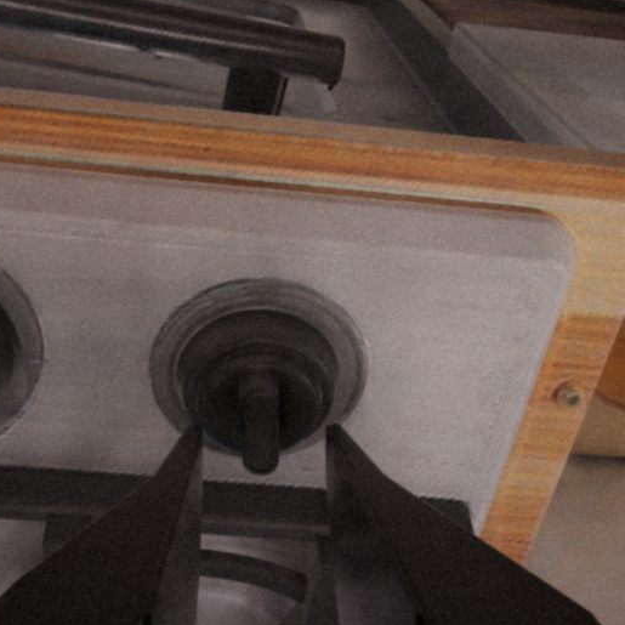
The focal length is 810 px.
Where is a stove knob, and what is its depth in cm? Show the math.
Position in the image: (257, 415)
Edge pixels: (203, 325), (313, 434)
Size in pixels = √((313 − 203)² + (434 − 325)²) = 155 px
Real size ≈ 3.4 cm
Distance from the camera = focal length × real size / size in pixels = 810 × 3.4 / 155 = 17.8 cm
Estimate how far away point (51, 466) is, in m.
0.200
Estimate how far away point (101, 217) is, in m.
0.169
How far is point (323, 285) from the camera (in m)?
0.177
